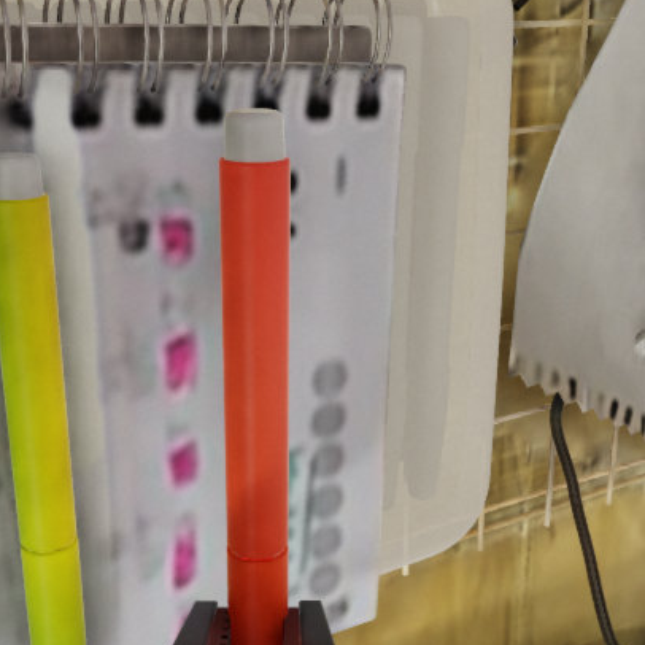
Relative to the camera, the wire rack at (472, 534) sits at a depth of 13.9 inches.
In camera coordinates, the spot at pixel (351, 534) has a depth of 9.2 inches.
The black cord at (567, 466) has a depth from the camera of 13.6 inches.
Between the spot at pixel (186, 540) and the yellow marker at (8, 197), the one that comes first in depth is the yellow marker at (8, 197).
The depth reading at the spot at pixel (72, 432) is 7.3 inches.
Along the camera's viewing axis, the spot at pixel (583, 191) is 12.3 inches out.
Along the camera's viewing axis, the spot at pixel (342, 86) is 7.6 inches out.
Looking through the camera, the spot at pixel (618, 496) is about 16.6 inches away.
